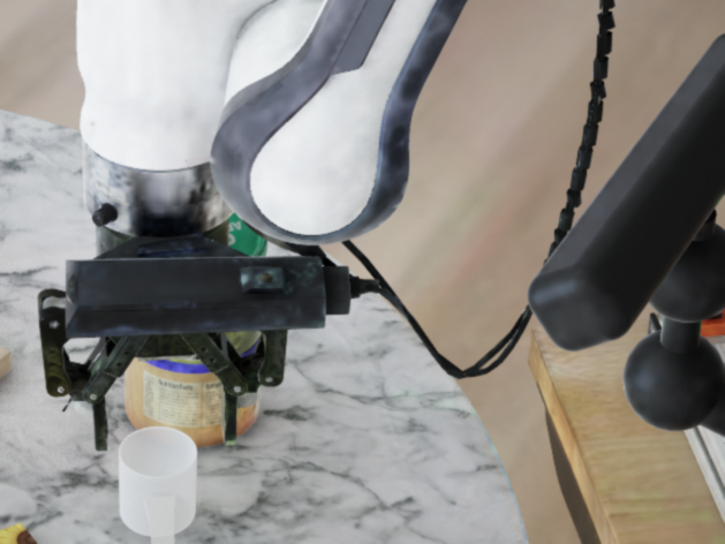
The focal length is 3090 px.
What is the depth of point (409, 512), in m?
1.836
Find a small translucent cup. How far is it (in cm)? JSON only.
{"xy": [150, 488], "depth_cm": 178.5}
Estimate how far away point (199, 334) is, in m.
1.732
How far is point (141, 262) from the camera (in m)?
1.633
